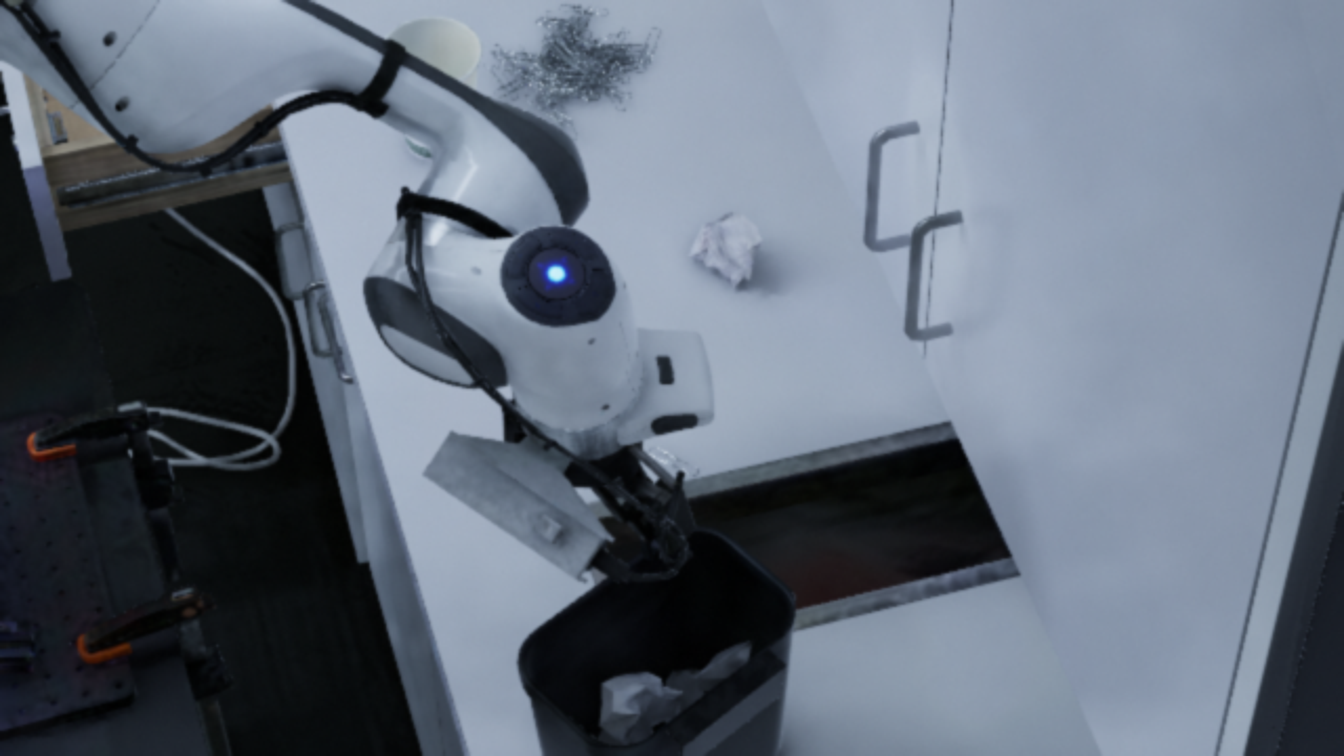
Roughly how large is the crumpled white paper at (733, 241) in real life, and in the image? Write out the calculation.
True span ≈ 5.0 cm
Edges: (716, 266), (750, 220)
Apparent span = √((750 − 716)² + (266 − 220)²) = 57 px
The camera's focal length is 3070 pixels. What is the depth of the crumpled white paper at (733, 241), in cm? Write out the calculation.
Distance from the camera = focal length × true span ÷ apparent span = 3070 × 5.0 ÷ 57 = 269.3 cm
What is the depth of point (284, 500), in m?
3.52
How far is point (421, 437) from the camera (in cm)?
249.2
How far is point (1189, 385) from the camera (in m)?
1.46
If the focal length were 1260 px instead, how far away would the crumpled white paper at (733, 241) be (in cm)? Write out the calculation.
Distance from the camera = focal length × true span ÷ apparent span = 1260 × 5.0 ÷ 57 = 110.5 cm
